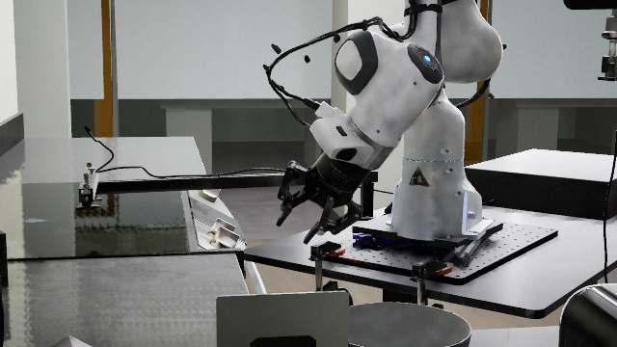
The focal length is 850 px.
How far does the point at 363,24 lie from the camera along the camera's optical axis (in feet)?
3.85

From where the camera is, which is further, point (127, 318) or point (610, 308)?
point (127, 318)

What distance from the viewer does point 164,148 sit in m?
2.98

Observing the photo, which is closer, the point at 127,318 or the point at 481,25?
the point at 127,318

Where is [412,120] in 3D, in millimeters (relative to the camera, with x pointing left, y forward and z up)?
(-147, 1209, 74)

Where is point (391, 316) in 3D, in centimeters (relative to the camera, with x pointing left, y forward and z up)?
(-10.4, 106.6, -17.9)

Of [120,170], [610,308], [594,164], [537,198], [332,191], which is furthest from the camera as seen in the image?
[120,170]

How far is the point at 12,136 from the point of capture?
2.98 m

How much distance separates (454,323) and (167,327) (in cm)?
39.6

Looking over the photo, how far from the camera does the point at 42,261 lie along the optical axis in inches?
58.90

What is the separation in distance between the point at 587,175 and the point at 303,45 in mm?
1045

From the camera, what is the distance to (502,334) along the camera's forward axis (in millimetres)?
1149

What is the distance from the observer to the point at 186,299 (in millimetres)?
1291

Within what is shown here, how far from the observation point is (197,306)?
4.118ft

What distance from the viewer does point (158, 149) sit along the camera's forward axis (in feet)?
9.71

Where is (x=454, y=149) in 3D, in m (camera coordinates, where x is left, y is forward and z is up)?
(-0.259, 1.517, 0.042)

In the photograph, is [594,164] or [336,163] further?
[594,164]

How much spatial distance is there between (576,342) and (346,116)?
1.995 ft

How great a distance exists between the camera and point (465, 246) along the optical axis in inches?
59.82

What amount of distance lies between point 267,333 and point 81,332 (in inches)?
30.54

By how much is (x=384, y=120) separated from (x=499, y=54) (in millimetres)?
357

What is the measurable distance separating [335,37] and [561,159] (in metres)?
1.27

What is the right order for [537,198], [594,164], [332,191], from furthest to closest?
[594,164] → [537,198] → [332,191]
